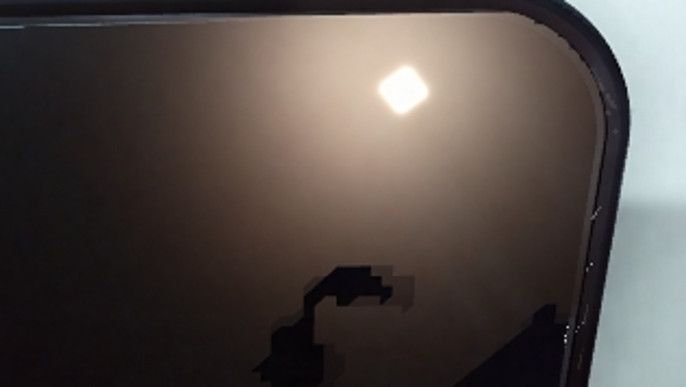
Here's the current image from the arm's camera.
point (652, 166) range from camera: 99 millimetres.
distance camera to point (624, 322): 106 millimetres.
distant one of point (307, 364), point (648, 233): Point (648, 233).
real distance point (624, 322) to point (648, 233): 11 millimetres.
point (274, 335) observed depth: 79 millimetres.
